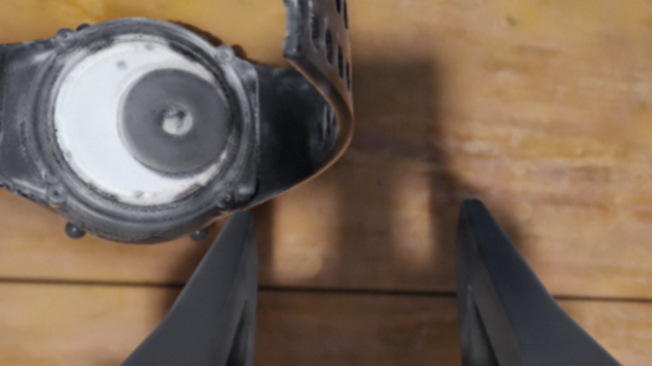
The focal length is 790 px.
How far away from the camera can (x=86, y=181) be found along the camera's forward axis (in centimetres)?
15.5

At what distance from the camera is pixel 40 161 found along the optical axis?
0.152 m

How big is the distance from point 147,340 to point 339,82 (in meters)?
0.048

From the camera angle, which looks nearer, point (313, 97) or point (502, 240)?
point (502, 240)

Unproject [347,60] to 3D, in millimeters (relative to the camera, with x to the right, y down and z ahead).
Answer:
(3, -20, 130)

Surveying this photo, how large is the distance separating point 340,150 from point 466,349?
0.043 m

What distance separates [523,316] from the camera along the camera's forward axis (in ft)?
0.328

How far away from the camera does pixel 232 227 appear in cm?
12.9

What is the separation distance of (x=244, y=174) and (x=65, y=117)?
1.46 inches

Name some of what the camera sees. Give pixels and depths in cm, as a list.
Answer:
- round disc (174,133): 16.2 cm
- black wristwatch (13,128): 15.4 cm

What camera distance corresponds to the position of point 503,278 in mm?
108

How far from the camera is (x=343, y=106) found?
0.126 m

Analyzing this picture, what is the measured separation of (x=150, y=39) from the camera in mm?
166

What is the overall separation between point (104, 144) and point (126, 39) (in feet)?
0.077

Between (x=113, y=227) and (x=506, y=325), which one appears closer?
(x=506, y=325)

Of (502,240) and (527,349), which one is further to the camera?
(502,240)

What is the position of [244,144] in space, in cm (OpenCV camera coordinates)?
(-1.7, -0.8, 16.7)

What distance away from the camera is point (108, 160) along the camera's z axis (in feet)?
0.513
